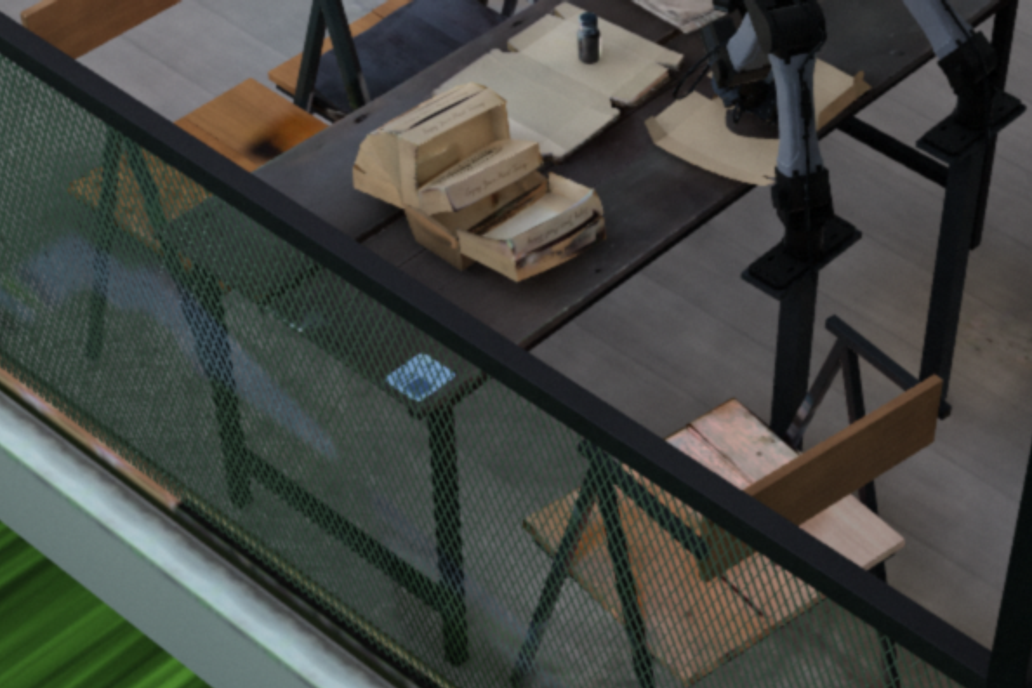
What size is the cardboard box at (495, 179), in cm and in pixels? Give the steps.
Actual size ≈ 20.7 cm
Opposite edges: (429, 220), (540, 152)
Apparent size = √((540 − 429)² + (220 − 152)²) = 130 px
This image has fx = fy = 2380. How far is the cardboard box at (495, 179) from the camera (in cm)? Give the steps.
Distance = focal length × actual size / apparent size = 2380 × 20.7 / 130 = 379.0 cm
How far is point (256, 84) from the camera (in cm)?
446.6
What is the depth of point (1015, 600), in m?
2.647
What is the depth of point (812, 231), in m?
3.741
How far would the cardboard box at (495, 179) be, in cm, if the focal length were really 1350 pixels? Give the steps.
Distance = focal length × actual size / apparent size = 1350 × 20.7 / 130 = 215.0 cm
